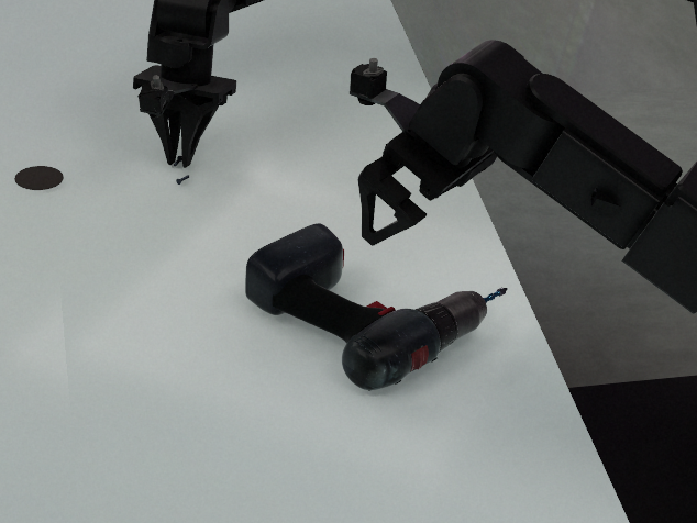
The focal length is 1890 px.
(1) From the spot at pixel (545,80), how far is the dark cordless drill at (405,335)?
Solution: around 0.31 metres
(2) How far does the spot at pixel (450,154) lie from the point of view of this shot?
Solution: around 1.65 metres
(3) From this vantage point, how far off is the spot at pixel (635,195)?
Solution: around 1.58 metres
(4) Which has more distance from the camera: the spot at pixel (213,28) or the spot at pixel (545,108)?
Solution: the spot at pixel (213,28)
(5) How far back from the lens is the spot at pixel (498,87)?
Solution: around 1.60 metres
